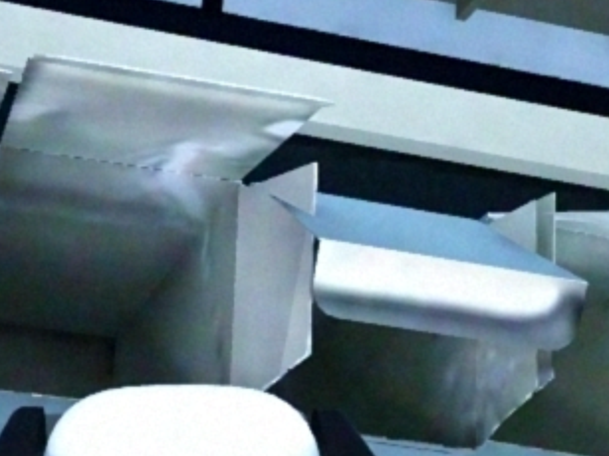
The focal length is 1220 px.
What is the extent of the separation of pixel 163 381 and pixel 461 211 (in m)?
0.217

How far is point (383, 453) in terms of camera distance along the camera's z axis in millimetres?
348

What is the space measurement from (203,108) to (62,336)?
230 mm

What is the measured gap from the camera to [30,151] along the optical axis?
12.73 inches

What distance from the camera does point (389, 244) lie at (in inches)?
11.43

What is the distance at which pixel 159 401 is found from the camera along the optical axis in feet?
0.411

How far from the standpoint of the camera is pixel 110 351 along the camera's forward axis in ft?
1.617

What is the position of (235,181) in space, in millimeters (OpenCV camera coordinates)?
(-19, -13, 340)

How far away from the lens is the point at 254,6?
0.557 metres

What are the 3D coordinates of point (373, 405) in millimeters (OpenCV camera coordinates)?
(23, 59, 412)

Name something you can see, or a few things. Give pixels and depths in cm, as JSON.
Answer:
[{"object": "blue carton", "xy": [445, 375], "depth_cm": 36.4}]

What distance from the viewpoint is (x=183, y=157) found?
32.2 cm

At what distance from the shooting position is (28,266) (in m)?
0.413
